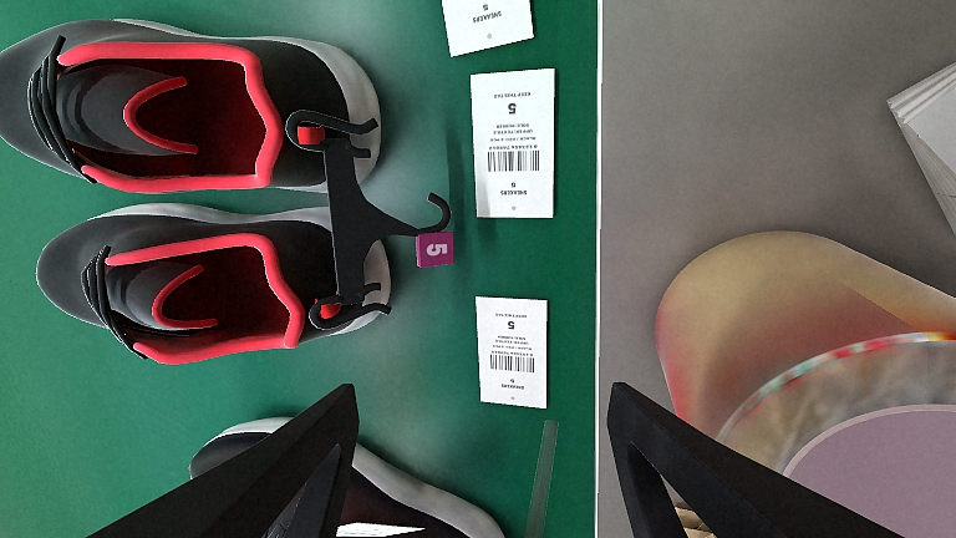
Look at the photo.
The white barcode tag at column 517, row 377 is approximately 0.05 m in width.
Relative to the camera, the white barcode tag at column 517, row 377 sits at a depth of 0.29 m.
